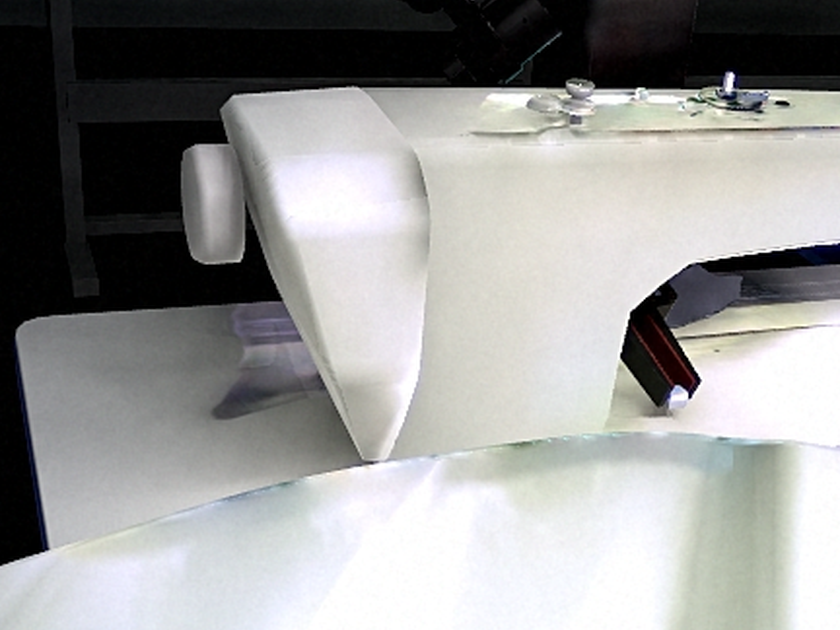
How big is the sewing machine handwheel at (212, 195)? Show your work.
Real size ≈ 7.1 cm
Opposite edges: (212, 143), (212, 263)
Size in pixels = 263 − 143 = 120 px
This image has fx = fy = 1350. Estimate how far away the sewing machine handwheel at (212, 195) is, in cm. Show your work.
Distance from the camera = focal length × real size ÷ size in pixels = 1350 × 7.1 ÷ 120 = 79.9 cm
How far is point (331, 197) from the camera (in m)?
0.75
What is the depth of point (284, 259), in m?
0.76
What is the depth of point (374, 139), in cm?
79.1
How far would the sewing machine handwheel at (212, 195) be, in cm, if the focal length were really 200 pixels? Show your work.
Distance from the camera = focal length × real size ÷ size in pixels = 200 × 7.1 ÷ 120 = 11.8 cm
